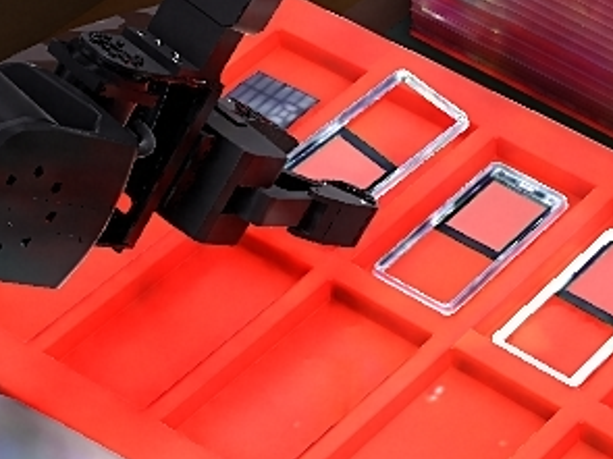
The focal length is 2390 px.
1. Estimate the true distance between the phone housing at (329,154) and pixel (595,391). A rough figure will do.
About 0.2 m.
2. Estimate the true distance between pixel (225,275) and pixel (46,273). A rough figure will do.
About 0.3 m.
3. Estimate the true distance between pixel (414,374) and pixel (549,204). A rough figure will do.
About 0.2 m.
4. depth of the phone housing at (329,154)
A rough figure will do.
About 1.4 m.
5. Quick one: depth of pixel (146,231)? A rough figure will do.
About 1.4 m.
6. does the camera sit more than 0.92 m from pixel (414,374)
Yes.
